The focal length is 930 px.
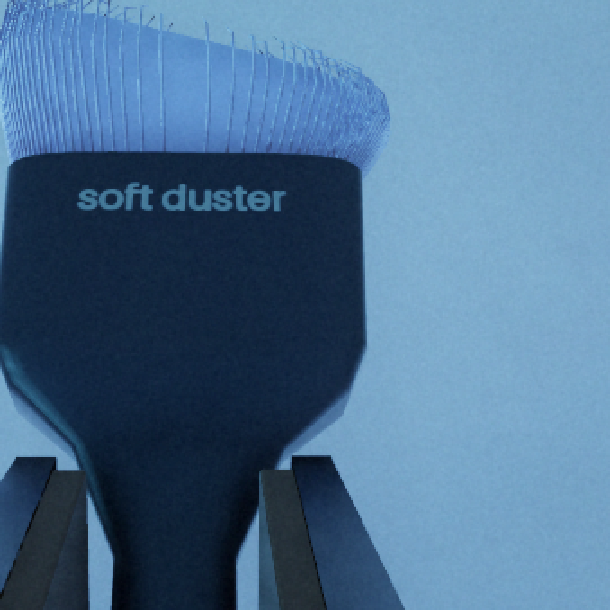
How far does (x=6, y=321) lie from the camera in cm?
9.9

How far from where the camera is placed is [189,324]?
0.326ft

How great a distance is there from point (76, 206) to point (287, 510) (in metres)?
0.046

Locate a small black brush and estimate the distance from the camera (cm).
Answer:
[146,303], 10.0 cm

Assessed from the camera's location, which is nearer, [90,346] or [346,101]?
[90,346]

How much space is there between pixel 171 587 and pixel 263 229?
0.040m

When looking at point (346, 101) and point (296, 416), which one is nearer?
point (296, 416)

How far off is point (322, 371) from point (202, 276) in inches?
0.66

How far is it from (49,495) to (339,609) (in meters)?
0.029

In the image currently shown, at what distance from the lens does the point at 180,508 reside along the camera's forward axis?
93 mm

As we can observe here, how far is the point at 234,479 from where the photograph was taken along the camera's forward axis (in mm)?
95

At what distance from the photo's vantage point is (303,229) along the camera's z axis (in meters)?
0.107

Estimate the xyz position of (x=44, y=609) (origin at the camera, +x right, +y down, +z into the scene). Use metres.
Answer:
(-0.018, 0.020, 0.064)

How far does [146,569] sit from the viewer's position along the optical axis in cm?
9.0

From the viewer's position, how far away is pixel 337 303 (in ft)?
0.339

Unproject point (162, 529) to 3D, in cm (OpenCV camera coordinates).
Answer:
(-1.4, 2.2, 9.2)

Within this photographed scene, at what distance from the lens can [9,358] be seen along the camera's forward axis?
9.7 cm
